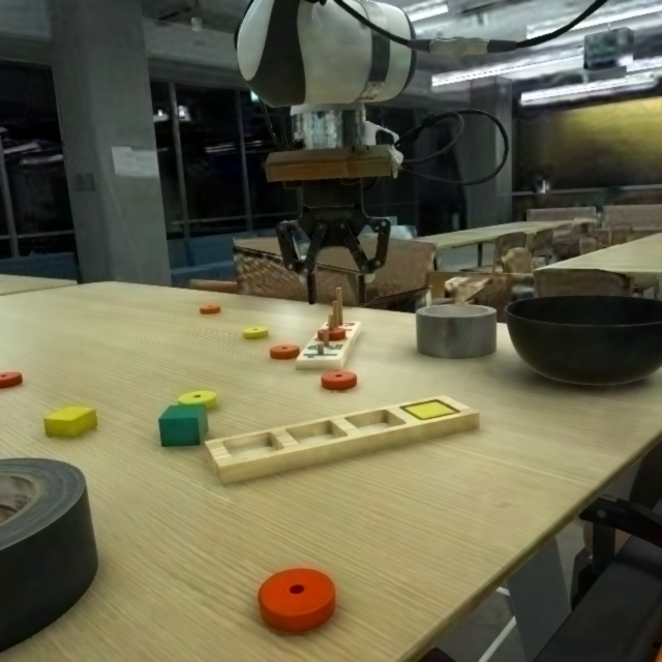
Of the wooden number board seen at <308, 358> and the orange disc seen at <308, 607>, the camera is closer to the orange disc.
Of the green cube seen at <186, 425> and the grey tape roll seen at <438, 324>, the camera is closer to the green cube.
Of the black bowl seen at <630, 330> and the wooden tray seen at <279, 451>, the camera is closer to the wooden tray.
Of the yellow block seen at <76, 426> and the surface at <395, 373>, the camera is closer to the yellow block seen at <76, 426>.
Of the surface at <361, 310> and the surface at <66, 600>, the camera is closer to the surface at <66, 600>.
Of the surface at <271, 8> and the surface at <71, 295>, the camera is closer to the surface at <271, 8>.
